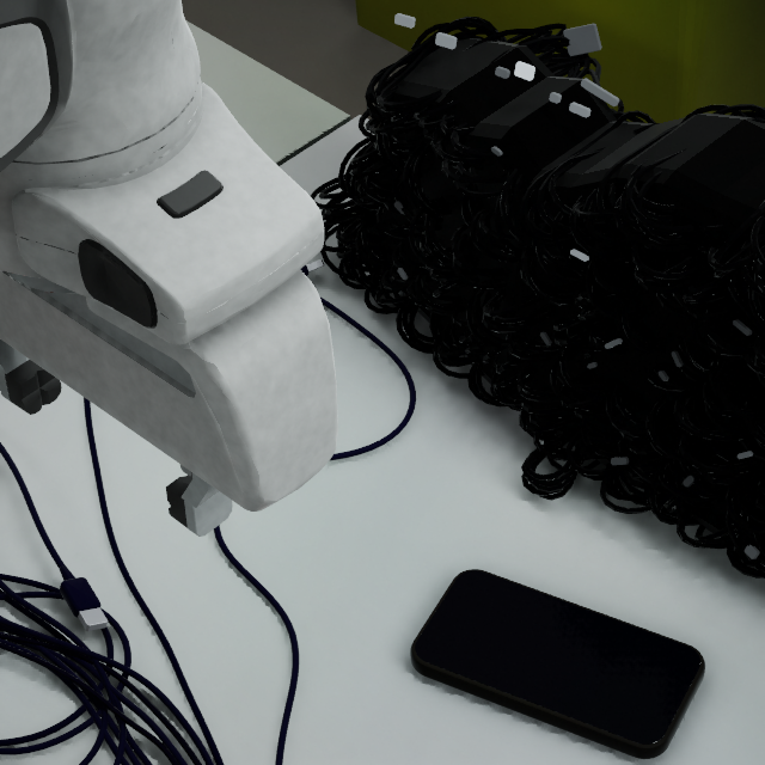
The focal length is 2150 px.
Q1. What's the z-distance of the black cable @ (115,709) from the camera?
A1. roughly 107.0 centimeters

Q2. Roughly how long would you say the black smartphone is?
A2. roughly 14.0 centimeters

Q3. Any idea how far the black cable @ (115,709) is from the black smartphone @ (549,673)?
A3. roughly 21.7 centimeters

